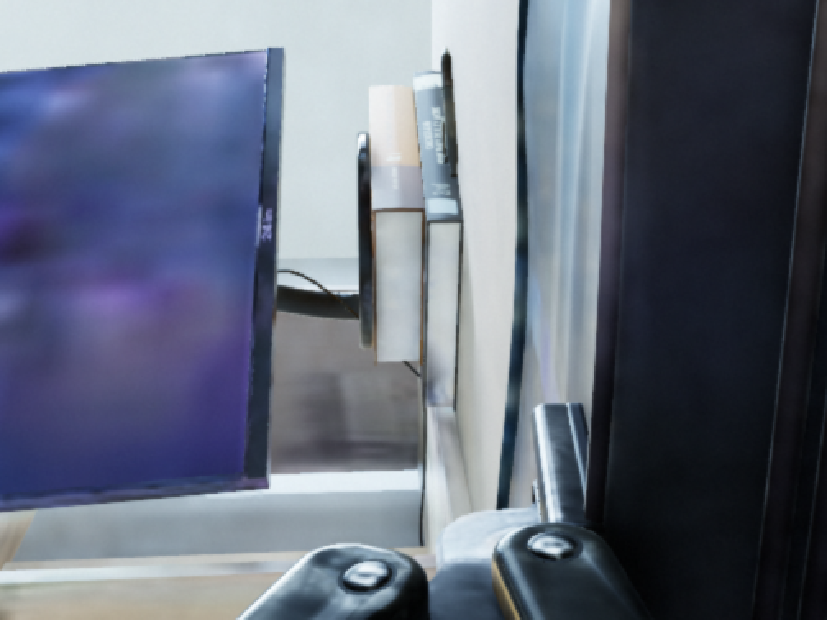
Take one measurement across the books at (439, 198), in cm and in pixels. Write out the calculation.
Physical size ≈ 32.2 cm
Edge pixels: (436, 70), (444, 406)
Apparent size = sqrt((444 - 436)^2 + (406 - 70)^2) = 336 px
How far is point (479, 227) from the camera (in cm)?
83.8
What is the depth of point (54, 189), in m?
1.133
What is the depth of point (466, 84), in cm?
92.5
